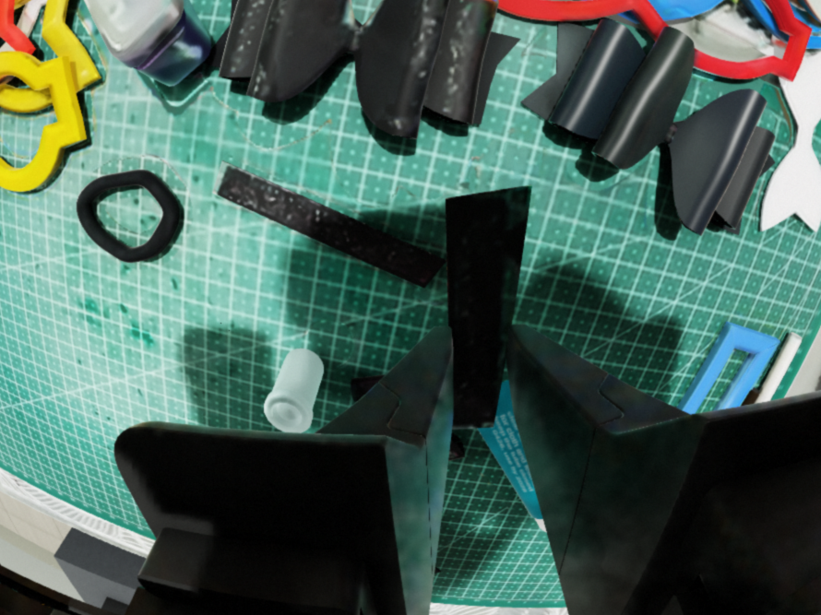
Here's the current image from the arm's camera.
- required lateral move for the black looped bow at (609, 76): Right
- the long black glitter strip at (279, 205) horizontal side vs hand: Left
- the black glitter looped bow at (412, 71) left-right relation to gripper: Left
- the black looped bow at (609, 76) vertical offset from gripper line, gripper frame: Up 0.066 m
